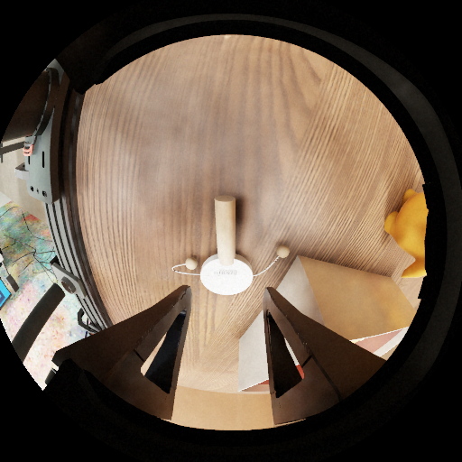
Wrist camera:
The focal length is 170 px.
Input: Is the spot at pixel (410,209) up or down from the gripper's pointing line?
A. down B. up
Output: B.
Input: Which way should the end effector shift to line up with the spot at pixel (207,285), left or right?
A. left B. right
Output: A.
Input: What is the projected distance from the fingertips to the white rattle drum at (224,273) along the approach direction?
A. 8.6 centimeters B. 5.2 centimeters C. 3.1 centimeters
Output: B.
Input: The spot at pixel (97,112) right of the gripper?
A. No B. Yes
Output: A.
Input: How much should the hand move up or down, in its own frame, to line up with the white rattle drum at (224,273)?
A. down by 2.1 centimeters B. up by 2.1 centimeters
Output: A.
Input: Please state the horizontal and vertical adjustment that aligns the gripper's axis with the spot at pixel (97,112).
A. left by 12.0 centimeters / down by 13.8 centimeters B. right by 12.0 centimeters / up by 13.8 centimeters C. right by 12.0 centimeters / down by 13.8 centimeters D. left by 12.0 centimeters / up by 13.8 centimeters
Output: D.
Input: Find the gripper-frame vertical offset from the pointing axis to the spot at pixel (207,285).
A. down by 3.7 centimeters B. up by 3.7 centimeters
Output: A.
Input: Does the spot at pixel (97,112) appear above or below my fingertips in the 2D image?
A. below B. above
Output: B.
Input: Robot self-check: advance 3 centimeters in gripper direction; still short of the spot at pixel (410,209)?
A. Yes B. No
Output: B.
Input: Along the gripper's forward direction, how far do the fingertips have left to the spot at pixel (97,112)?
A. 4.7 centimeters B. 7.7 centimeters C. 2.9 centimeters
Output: A.
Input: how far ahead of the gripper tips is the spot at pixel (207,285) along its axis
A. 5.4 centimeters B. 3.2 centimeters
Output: A.
